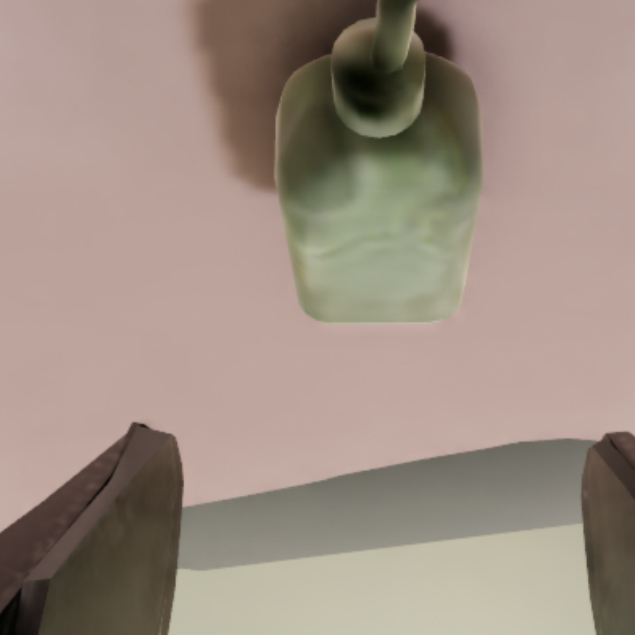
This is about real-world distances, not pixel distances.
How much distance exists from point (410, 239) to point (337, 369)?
0.128m

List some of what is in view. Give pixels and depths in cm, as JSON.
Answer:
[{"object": "small green bottle", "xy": [385, 236], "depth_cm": 15.5}]

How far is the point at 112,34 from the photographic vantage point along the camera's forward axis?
149 millimetres

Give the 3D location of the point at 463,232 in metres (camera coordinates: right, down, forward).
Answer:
(0.019, -0.011, 0.156)

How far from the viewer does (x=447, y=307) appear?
0.594 ft

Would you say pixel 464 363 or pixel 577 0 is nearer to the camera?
pixel 577 0

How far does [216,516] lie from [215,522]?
0.016 meters

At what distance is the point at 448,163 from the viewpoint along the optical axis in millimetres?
141

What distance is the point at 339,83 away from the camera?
0.132 metres

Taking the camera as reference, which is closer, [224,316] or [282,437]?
[224,316]

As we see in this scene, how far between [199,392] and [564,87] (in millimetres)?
162

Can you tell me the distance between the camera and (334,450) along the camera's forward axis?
0.356 m

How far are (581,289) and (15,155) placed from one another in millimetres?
109

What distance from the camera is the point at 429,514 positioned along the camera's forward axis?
0.488 metres

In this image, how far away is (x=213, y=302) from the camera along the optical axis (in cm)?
24.0

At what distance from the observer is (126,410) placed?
318 millimetres

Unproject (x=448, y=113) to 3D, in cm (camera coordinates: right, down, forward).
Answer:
(1.5, -2.4, 14.1)
